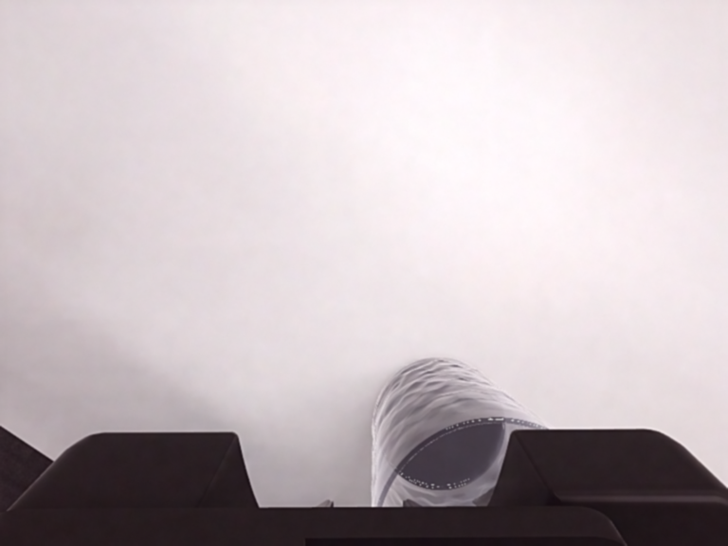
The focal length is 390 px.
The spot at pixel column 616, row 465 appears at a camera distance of 4.2 cm.
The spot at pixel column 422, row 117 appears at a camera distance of 22.0 cm.
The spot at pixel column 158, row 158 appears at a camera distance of 22.2 cm.
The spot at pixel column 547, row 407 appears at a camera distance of 21.9 cm.
